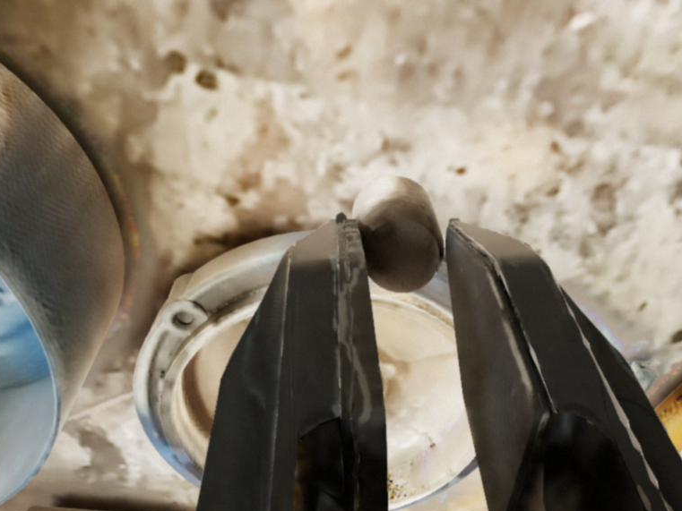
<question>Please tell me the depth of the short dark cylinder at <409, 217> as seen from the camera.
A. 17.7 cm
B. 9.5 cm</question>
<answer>B.</answer>
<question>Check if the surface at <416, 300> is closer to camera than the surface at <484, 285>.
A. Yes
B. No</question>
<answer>B.</answer>
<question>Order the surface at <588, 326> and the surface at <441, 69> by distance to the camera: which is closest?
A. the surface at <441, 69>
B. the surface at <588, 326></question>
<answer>B.</answer>
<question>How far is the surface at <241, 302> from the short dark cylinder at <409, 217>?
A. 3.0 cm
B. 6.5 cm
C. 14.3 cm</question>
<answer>B.</answer>
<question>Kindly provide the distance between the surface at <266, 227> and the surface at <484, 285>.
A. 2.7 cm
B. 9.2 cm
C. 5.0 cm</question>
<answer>B.</answer>
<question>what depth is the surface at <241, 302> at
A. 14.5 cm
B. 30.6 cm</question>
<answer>A.</answer>
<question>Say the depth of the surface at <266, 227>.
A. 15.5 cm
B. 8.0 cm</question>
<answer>A.</answer>
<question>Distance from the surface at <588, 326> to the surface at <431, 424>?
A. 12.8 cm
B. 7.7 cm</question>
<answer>A.</answer>
